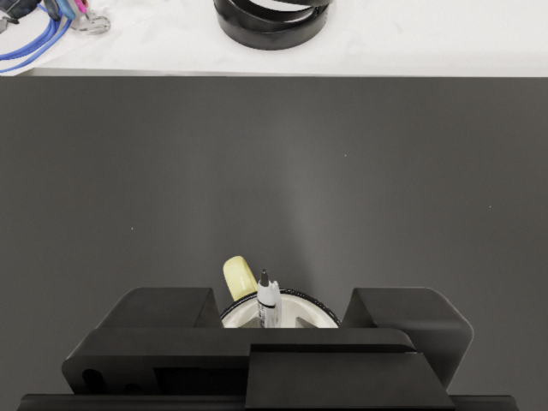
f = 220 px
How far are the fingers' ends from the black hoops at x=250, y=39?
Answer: Around 39.7cm to the black hoops at x=250, y=39.
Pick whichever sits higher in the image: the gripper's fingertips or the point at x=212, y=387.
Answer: The gripper's fingertips are higher in the image.
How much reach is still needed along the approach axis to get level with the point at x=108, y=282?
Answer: Roughly 6.9cm.
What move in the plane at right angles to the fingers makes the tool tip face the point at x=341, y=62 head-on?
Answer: 10.4cm to the right and 20.4cm up.
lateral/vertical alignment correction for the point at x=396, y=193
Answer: 13.9cm to the right and 4.4cm up.
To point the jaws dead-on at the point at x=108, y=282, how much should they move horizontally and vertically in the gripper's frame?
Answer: Shift 17.0cm to the left and 2.7cm down.
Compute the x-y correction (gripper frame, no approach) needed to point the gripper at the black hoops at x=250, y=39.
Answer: Shift 4.0cm to the left and 23.6cm up.
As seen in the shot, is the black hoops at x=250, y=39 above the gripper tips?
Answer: Yes.
